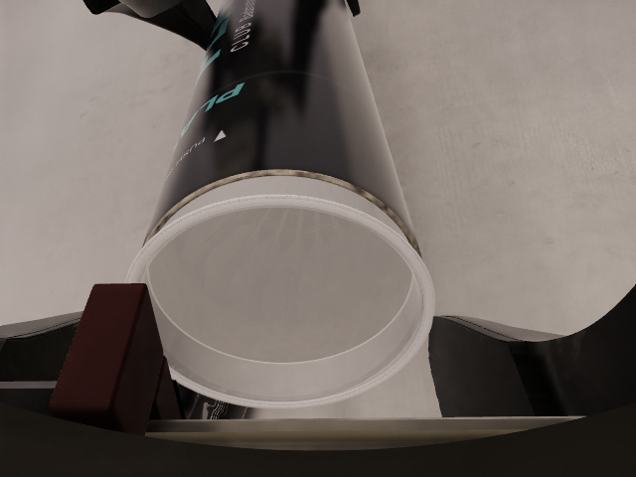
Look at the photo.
[INFO] depth to the black shuttlecock tube at (302, 85) (mm): 179
[INFO] point (530, 309) camera distance (mm): 345
[INFO] the clear round tube lid at (352, 270) z-depth (mm): 157
